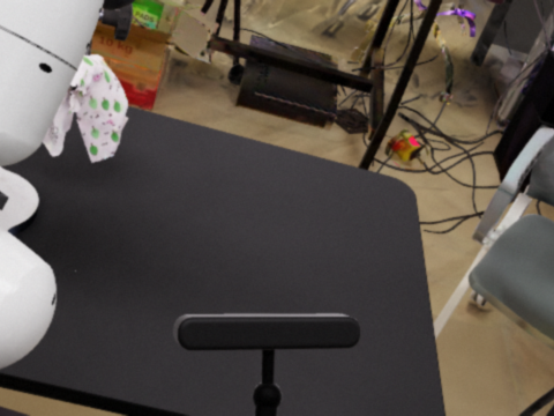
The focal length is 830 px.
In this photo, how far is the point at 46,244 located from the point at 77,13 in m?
0.676

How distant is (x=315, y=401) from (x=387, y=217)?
491mm

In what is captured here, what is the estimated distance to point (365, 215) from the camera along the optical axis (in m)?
1.545

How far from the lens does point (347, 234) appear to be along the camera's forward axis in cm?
148.6

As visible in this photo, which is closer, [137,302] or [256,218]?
[137,302]

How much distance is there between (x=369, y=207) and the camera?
61.77 inches

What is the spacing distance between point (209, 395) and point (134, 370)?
0.350ft

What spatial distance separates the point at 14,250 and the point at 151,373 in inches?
20.69

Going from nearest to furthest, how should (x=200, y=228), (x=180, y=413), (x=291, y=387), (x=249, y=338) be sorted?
(x=249, y=338) < (x=180, y=413) < (x=291, y=387) < (x=200, y=228)

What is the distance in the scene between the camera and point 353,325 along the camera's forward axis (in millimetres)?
781

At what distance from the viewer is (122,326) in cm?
117.3

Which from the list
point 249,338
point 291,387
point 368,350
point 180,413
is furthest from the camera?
point 368,350

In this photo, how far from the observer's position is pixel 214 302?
4.136 ft

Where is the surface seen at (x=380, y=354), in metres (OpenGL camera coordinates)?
(0.158, -0.224, -1.274)

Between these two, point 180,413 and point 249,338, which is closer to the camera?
point 249,338

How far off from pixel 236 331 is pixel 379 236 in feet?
2.595

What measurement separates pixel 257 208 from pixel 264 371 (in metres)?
0.720

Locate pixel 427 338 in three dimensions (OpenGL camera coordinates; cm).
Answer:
(24.1, -20.8, -133.2)

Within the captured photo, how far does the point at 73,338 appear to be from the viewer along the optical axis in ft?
3.717

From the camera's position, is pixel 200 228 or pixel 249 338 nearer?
pixel 249 338

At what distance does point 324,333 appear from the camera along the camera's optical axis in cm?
77.3

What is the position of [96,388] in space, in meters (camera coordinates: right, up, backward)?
(-0.235, -0.235, -1.079)

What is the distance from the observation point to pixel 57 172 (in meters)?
1.393
